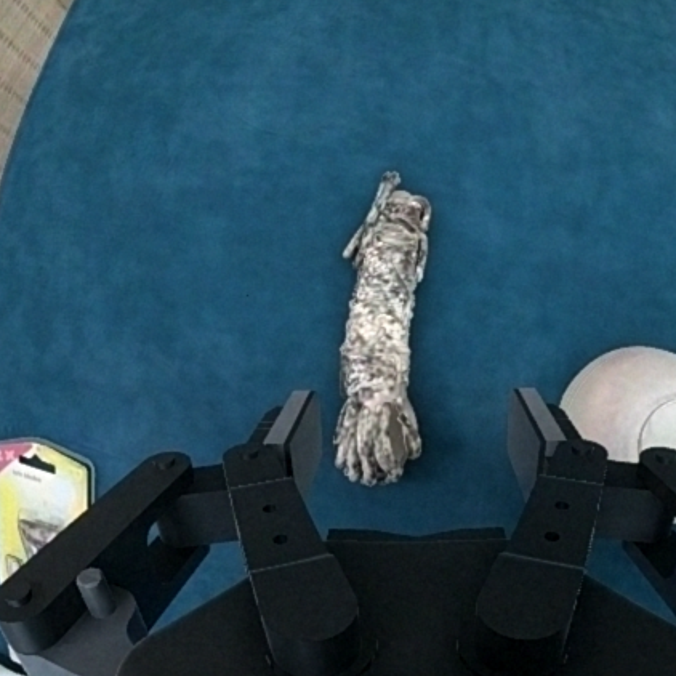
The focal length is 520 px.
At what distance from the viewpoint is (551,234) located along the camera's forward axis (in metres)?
0.30

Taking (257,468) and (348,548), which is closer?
(348,548)

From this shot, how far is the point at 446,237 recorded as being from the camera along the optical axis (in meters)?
0.31

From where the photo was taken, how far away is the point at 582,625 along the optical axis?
58mm

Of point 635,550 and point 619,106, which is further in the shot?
point 619,106

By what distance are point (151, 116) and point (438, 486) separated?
1.067ft

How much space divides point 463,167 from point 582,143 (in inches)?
3.31

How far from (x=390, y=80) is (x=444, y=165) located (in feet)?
0.25

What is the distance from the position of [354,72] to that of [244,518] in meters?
0.33

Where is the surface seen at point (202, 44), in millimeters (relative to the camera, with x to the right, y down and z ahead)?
(-111, -225, 352)

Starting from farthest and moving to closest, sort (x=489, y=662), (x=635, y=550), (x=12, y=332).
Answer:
(x=12, y=332)
(x=635, y=550)
(x=489, y=662)

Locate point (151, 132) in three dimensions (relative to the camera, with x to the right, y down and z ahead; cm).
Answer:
(-14.0, -14.9, 34.9)

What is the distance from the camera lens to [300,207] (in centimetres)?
32.4

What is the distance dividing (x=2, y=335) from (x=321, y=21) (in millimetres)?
337

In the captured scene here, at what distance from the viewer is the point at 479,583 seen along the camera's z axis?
70 mm

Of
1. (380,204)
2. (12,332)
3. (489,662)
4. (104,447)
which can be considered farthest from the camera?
(12,332)

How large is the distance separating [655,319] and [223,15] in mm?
388

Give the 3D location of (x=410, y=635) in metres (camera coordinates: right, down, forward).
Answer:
(0.009, 0.040, 0.062)

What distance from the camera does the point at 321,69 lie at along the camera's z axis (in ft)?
1.10

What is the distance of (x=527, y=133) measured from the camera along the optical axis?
0.31 meters

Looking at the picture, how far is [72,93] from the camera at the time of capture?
0.37m

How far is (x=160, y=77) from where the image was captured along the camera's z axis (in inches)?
13.94

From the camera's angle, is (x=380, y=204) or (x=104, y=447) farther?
(x=104, y=447)
